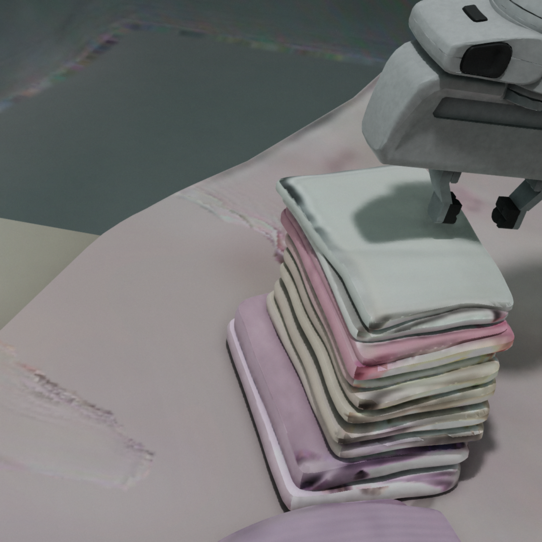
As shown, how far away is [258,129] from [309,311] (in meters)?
1.33

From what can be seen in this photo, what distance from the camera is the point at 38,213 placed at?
2.06 m

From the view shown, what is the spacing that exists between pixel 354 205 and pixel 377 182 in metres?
0.04

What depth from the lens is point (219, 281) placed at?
1164 mm

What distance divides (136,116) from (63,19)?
1.191ft

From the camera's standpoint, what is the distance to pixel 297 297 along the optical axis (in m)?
1.01

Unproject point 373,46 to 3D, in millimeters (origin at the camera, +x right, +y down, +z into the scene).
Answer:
(188, -414, 2550)

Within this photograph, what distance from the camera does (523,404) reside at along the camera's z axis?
1.06 meters

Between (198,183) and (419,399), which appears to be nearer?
(419,399)

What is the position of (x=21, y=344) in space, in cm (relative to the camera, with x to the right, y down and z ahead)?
(-19.6, 5.8, 108.4)

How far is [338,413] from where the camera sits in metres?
0.94

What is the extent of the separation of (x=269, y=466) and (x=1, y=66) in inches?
61.32

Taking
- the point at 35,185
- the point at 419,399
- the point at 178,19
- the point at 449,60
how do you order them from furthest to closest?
the point at 178,19, the point at 35,185, the point at 419,399, the point at 449,60

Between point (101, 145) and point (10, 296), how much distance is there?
1.11 m

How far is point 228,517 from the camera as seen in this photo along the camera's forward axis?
3.126 ft

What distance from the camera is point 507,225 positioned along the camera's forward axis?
0.97 metres

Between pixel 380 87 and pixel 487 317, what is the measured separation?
0.17 meters

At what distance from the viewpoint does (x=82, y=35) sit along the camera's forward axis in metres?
2.50

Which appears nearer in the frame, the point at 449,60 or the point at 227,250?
the point at 449,60

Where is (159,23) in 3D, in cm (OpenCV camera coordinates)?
(-20.7, -45.9, 256.3)

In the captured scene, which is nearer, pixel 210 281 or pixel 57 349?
pixel 57 349

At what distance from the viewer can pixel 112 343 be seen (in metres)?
1.09

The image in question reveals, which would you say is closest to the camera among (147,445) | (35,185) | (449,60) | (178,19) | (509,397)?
(449,60)
